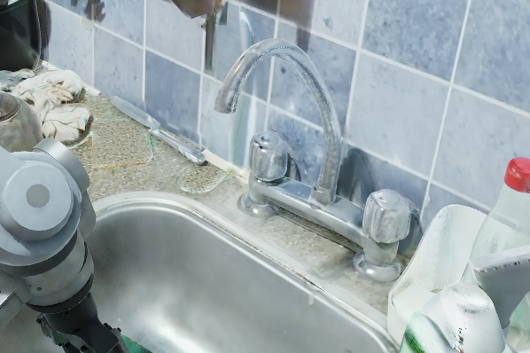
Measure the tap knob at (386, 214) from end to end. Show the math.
True size ≈ 5.7 cm
Edges: (386, 188), (386, 243)
Size in pixels = 243 - 188 = 55 px
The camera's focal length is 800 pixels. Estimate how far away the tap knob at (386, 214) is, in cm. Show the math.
Distance = focal length × true size / size in pixels = 800 × 5.7 / 55 = 82.9 cm
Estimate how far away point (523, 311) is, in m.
0.80
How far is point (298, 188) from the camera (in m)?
0.93
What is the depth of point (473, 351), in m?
0.44
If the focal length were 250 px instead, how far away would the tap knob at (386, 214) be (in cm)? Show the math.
Distance = focal length × true size / size in pixels = 250 × 5.7 / 55 = 25.9 cm
